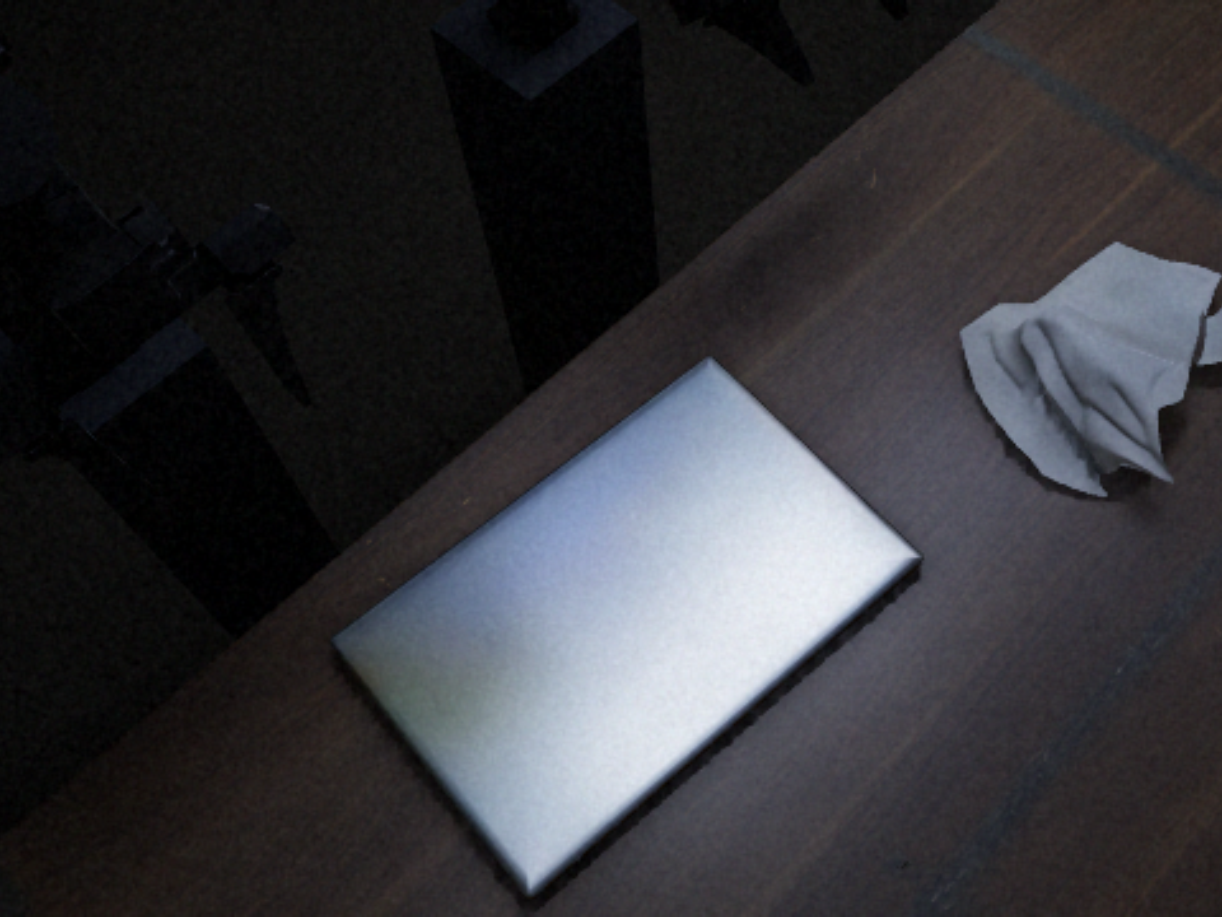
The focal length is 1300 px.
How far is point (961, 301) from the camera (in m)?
1.057
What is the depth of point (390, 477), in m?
1.988
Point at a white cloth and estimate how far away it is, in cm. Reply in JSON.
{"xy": [1131, 350], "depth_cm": 95.0}
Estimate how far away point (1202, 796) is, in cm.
86.1
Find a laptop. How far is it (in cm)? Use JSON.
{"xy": [630, 579], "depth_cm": 93.1}
